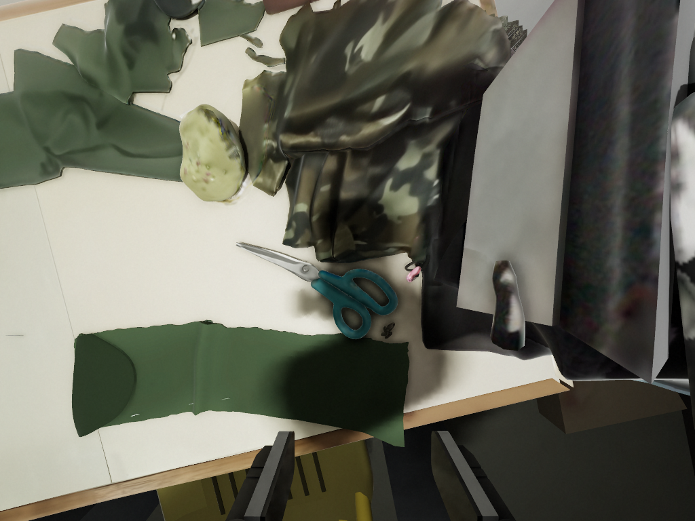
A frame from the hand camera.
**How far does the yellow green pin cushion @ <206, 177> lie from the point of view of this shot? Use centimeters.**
24.9 centimeters from the camera.

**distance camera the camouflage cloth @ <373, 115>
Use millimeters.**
Estimated at 235 millimeters.

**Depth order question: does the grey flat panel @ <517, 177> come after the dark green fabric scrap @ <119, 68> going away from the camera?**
nope

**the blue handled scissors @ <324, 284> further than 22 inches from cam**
nope

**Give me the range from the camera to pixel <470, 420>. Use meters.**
Maybe 1.047 meters.

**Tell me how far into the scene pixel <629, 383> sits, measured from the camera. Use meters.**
0.919 meters.

